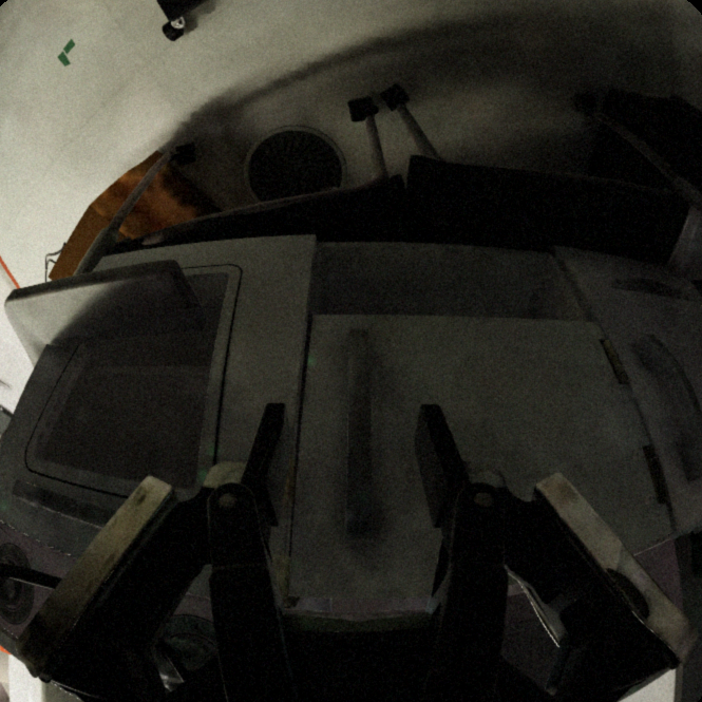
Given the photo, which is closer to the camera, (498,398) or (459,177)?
(498,398)

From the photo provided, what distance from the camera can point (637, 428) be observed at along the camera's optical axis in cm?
17.6

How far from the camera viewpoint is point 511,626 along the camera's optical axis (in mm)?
111

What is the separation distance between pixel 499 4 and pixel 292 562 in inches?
34.85

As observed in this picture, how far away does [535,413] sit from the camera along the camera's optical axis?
0.19m

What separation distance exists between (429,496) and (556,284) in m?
0.29

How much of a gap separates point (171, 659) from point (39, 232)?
135.2 cm

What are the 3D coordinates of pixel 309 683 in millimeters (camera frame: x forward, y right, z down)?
(38, -7, 57)

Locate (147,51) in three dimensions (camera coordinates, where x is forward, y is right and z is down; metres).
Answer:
(0.439, -0.444, -0.663)

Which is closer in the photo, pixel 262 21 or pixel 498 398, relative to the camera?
pixel 498 398

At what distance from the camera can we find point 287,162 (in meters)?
0.70

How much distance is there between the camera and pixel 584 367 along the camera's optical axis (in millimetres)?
210

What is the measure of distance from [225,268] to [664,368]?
14.73 inches

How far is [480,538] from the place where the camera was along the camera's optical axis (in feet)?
0.20

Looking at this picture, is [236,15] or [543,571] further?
[236,15]

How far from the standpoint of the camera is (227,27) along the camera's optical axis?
1.423 ft

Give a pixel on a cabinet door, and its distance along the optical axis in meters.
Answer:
[676,337], 0.227 meters

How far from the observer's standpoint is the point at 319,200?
1.076 ft
